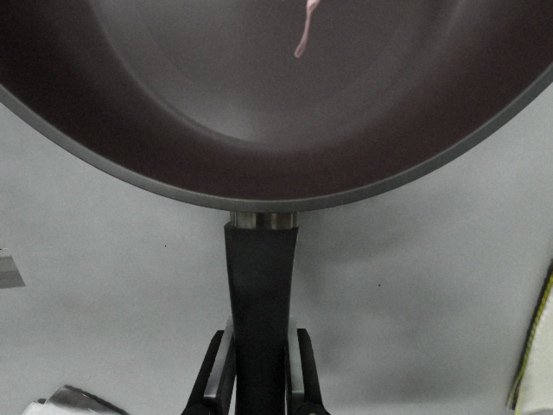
Along the camera's viewing axis, the spot at (461, 402) is 206 mm out.
Between the spot at (1, 79) and the spot at (204, 247), the one closer to the camera is the spot at (1, 79).
The spot at (485, 238) lies at roughly 160 mm from the camera.
Of the spot at (62, 187) and the spot at (301, 183), nearest the camera position is the spot at (301, 183).
Seen from the camera, the spot at (409, 340) lies at a depth of 183 mm.
